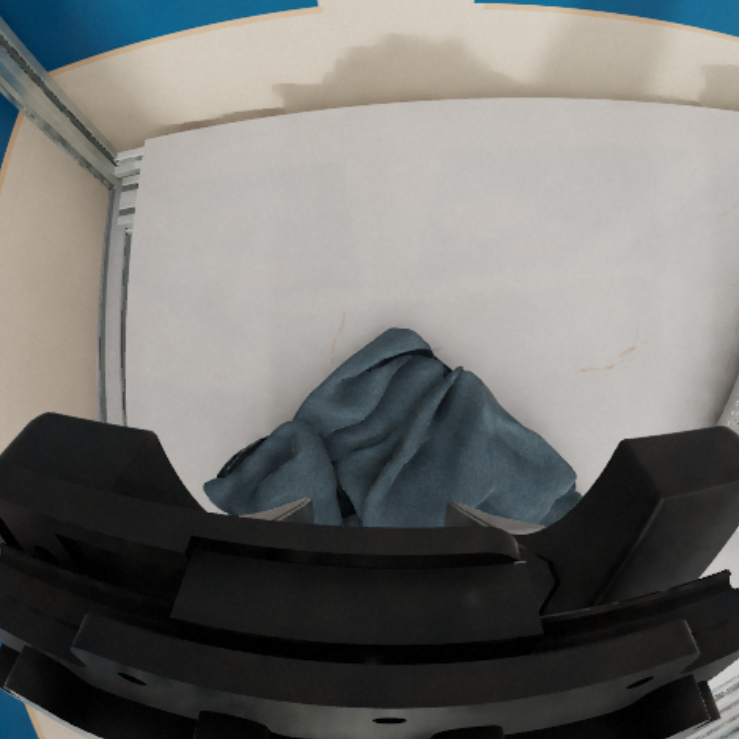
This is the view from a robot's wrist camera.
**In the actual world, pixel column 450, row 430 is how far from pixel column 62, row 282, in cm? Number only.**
38.5

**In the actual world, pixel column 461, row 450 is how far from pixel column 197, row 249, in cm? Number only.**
28.6

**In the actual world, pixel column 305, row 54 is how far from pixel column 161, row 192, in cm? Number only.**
19.6

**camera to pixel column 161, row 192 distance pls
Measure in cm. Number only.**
38.9

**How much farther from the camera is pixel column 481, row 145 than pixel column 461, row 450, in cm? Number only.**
8.1

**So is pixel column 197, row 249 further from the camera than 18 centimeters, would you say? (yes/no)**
Yes

